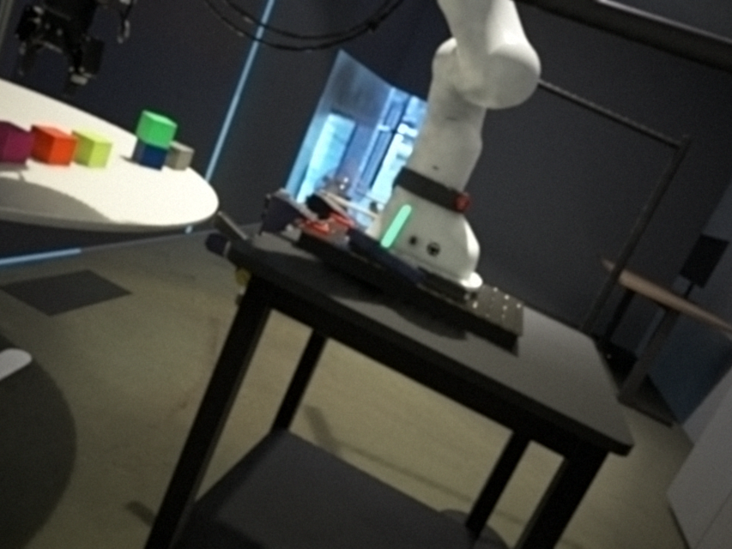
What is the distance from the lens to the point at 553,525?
32.47 inches

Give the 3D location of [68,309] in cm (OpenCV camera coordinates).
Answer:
(-101.7, 11.9, 213.2)

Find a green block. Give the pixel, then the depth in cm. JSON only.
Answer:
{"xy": [148, 124], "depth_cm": 128.4}

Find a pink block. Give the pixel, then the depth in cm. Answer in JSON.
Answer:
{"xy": [16, 141], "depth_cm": 95.6}

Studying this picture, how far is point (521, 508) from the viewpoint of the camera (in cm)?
210.2

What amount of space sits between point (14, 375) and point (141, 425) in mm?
362

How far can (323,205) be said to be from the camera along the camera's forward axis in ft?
3.95

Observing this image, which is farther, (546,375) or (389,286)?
(389,286)

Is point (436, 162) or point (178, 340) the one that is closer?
point (436, 162)

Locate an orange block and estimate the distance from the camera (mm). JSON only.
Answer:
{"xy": [48, 149], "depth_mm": 1029}

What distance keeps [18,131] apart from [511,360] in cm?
82.5

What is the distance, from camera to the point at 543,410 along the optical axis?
0.78m

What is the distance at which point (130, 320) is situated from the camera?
7.353 feet

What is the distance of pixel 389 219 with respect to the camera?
1029 mm

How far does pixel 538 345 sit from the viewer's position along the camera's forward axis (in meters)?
1.07

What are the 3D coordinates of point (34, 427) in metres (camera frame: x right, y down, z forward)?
(-0.806, 0.373, 1.522)

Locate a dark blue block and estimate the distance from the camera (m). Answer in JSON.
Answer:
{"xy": [148, 156], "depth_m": 1.302}

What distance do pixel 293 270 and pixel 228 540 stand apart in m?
0.52

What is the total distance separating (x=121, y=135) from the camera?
5.014 feet

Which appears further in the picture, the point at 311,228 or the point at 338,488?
the point at 338,488

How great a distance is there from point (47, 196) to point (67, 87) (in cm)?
19.8
